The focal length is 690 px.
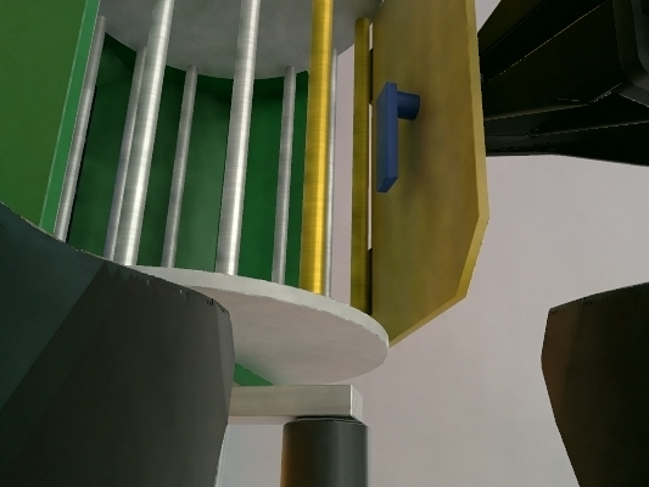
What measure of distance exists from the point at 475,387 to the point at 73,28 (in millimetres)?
448

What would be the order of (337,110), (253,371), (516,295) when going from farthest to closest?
(337,110), (516,295), (253,371)

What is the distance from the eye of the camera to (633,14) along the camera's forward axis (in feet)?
0.470

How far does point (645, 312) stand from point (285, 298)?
0.090 meters

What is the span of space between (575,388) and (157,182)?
239 mm

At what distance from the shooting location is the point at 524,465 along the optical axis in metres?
0.491

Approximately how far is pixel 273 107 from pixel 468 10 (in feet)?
0.524

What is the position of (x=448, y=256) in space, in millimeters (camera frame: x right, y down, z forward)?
(31, 3, 170)

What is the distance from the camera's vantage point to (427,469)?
1.666 feet

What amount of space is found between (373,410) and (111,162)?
32.2cm

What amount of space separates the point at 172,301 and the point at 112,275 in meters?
0.017

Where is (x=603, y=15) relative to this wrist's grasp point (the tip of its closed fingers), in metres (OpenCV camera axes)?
(0.055, -0.060, 0.040)

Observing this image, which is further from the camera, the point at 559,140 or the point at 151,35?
the point at 559,140

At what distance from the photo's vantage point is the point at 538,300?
1.804 ft

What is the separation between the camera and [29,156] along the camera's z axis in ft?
0.436

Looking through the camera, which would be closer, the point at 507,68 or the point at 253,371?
the point at 507,68

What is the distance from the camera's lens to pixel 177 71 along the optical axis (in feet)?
1.035

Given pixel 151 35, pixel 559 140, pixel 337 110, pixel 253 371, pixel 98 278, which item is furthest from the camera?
pixel 337 110

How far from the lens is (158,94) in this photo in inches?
6.58

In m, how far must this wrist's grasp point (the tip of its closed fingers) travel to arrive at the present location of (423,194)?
0.085

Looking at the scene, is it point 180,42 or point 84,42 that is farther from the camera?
point 180,42

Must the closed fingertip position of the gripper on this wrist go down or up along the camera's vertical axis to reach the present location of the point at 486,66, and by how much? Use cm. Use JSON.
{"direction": "up", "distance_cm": 5.9}

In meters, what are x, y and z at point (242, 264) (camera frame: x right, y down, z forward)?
(-0.035, 0.009, 0.298)

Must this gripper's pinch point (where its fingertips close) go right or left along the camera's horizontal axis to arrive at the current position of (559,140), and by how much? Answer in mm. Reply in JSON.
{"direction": "right", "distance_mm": 62}

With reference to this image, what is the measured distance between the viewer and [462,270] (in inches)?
6.34

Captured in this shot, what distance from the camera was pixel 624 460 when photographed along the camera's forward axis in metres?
0.082

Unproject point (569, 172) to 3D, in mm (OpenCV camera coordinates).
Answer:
(215, -63, 600)
